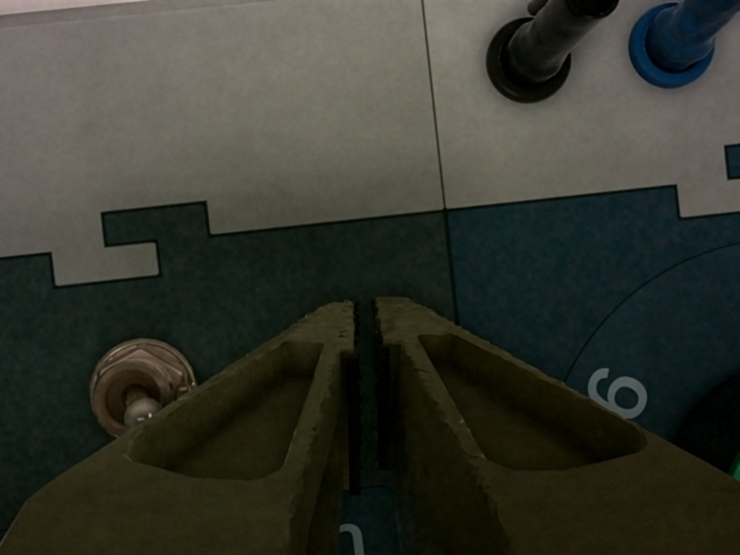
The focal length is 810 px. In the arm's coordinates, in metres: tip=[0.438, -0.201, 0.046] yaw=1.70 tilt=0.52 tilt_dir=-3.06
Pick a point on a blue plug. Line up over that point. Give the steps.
Blue plug: pixel (676, 40)
Where the gripper would land: (364, 332)
Offset right in the image ≈ 0.046 m
Offset up in the image ≈ 0.044 m
Image right, in the arm's axes = (cos(yaw), sin(yaw)) = (cos(1.70), sin(1.70)) = (-0.129, 0.992)
Image up, in the arm's axes = (-sin(yaw), cos(yaw)) = (-0.992, -0.129)
Move = offset right * image right + offset up * image up = 0.046 * (-0.129, 0.992) + 0.044 * (-0.992, -0.129) = (-0.050, 0.040) m
Target = tip + move = (0.438, -0.201) + (-0.050, 0.040) = (0.388, -0.161) m
Distance to move = sqrt((-0.050)^2 + 0.040^2) = 0.064 m
Lined up already (within 0.02 m)? 0.064 >= 0.02, so no
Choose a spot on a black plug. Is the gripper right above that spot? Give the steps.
Black plug: pixel (544, 55)
Where the gripper would land: (364, 332)
Offset right in the image ≈ 0.026 m
Offset up in the image ≈ 0.041 m
Image right, in the arm's axes = (cos(yaw), sin(yaw)) = (cos(1.70), sin(1.70)) = (-0.129, 0.992)
Image up, in the arm's axes = (-sin(yaw), cos(yaw)) = (-0.992, -0.129)
Move = offset right * image right + offset up * image up = 0.026 * (-0.129, 0.992) + 0.041 * (-0.992, -0.129) = (-0.044, 0.021) m
Target = tip + move = (0.438, -0.201) + (-0.044, 0.021) = (0.394, -0.180) m
Distance to move = sqrt((-0.044)^2 + 0.021^2) = 0.049 m
Lined up (within 0.02 m)? 0.049 >= 0.02, so no
